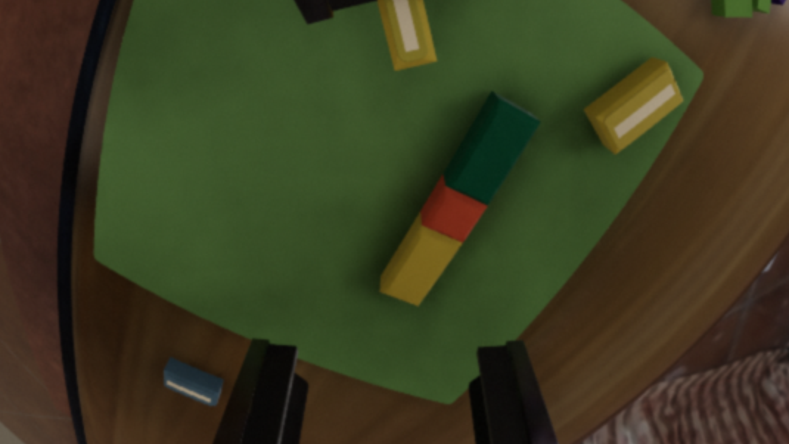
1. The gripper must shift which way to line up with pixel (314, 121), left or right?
left
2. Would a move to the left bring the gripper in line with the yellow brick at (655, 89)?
no
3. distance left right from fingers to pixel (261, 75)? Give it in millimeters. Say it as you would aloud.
left by forty millimetres
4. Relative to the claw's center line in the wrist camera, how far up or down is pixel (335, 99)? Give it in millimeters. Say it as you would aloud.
up by fifty-three millimetres
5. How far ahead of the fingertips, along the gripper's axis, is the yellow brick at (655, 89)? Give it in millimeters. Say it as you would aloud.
forty-six millimetres
